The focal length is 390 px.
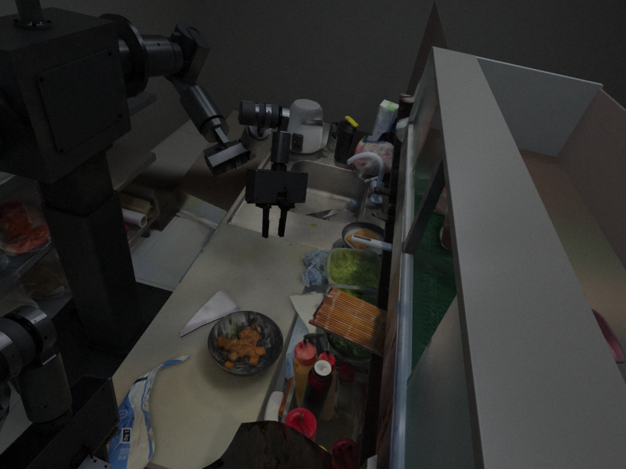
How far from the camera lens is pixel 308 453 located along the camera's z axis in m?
0.641

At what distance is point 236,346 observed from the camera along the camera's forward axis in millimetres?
939

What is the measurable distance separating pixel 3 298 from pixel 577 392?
2.166m

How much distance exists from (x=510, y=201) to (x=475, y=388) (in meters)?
0.324

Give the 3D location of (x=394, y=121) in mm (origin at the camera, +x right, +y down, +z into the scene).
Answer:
(388, -540, 1842)

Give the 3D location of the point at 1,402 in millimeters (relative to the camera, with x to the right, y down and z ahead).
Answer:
(-352, 190, 438)

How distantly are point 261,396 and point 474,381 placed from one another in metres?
0.660

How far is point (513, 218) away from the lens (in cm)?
50.7

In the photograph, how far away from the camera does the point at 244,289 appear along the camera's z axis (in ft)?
3.618

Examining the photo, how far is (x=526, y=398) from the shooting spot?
0.305 m

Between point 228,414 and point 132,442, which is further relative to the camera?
point 228,414

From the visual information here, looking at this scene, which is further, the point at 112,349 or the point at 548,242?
the point at 112,349

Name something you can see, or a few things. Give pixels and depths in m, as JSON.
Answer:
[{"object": "dark mixing bowl", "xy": [234, 323], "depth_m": 0.961}]

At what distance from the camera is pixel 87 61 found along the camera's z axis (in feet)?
2.923

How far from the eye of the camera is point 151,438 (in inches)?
29.84

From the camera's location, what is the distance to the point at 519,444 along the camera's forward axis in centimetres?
27.6

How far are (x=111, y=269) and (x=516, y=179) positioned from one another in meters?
1.162

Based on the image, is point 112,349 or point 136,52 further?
point 112,349
